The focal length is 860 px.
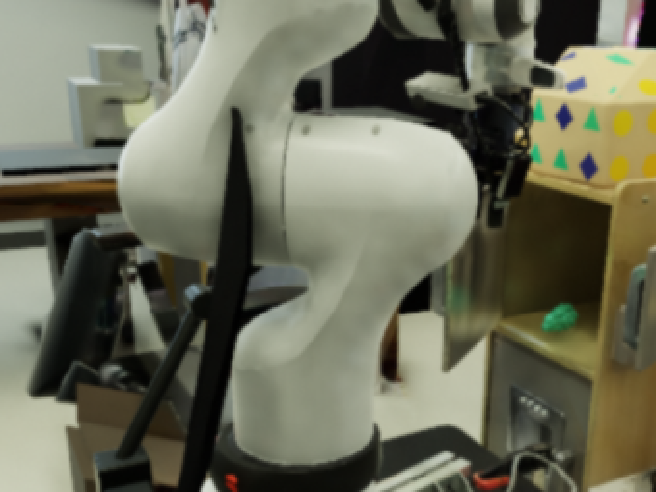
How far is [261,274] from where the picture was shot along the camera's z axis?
1801 mm

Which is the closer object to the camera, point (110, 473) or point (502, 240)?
point (110, 473)

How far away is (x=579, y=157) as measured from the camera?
1.19 meters

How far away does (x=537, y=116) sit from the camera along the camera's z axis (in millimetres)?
1271

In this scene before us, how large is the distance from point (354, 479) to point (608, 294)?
0.63 metres

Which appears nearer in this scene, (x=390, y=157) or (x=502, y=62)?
(x=390, y=157)

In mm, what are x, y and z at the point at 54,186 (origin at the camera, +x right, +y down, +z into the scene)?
(-762, -160, 2598)

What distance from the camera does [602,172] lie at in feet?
3.79

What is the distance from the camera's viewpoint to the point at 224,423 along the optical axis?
5.147 feet

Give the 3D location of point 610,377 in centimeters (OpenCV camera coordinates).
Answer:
(40.5, 18.7, 118.7)

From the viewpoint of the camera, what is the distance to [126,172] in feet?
2.02

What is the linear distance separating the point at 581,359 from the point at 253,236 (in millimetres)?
789

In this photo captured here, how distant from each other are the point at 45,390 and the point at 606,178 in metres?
1.48

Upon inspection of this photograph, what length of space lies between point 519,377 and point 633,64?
51.0 cm

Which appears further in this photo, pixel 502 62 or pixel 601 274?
pixel 601 274

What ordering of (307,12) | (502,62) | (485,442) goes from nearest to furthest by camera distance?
(307,12)
(502,62)
(485,442)

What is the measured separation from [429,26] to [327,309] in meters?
0.52

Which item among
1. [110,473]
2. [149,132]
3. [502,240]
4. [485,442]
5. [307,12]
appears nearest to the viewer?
[307,12]

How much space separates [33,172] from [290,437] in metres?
2.26

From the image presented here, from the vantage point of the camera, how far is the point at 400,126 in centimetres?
60.2

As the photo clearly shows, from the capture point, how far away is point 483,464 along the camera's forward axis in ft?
3.40

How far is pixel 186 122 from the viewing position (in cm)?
59.8

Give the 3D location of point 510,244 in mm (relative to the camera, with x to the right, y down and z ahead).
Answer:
(299, -4, 1395)
